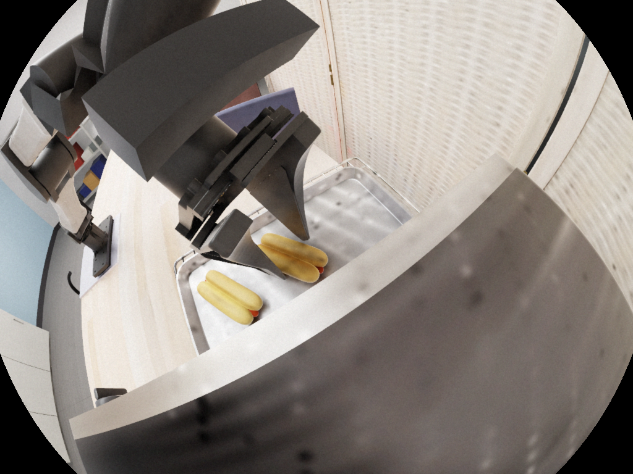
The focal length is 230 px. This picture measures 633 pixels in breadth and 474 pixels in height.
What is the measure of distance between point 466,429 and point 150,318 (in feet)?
1.540

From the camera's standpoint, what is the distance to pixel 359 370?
0.251 ft

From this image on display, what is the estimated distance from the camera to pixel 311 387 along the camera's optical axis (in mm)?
76

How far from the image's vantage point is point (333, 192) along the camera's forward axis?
264 mm

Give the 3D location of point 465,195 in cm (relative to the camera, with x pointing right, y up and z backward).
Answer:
(8.1, 2.2, -10.7)

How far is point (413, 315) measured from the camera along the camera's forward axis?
0.083 meters

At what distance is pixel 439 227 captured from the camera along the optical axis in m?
0.101

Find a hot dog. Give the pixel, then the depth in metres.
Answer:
(235,293), 0.200 metres

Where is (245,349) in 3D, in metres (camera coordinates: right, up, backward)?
(-0.030, -0.048, -0.089)

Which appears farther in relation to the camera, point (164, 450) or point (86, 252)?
point (86, 252)

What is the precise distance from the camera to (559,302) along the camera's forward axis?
2.57 inches

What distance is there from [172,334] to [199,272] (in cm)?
18.3

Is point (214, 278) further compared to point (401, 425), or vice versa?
point (214, 278)

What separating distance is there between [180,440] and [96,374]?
51.8cm

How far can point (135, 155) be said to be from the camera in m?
0.042

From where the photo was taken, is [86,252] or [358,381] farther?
[86,252]

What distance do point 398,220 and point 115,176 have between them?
1047mm

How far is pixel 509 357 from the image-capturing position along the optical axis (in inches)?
2.49
